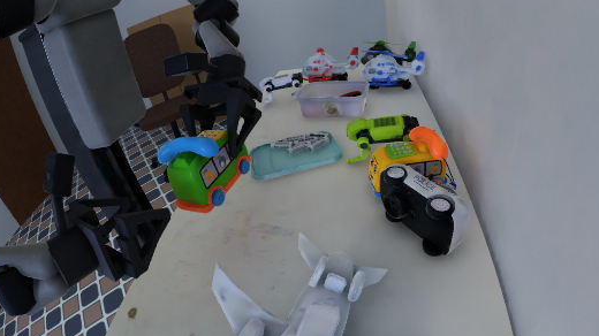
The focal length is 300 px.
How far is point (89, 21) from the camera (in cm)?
41.2
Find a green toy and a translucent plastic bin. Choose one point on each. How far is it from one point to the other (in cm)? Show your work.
Green toy: at (385, 126), depth ≈ 50.0 cm
Translucent plastic bin: at (325, 102), depth ≈ 69.6 cm
Offset across the image ≈ 14.0 cm
Depth offset = 69.6 - 50.0 = 19.6 cm
Straight-line distance = sqrt(offset across the image^2 + depth offset^2) = sqrt(14.0^2 + 19.6^2) = 24.1 cm
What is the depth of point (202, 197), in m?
0.344
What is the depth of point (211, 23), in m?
0.382
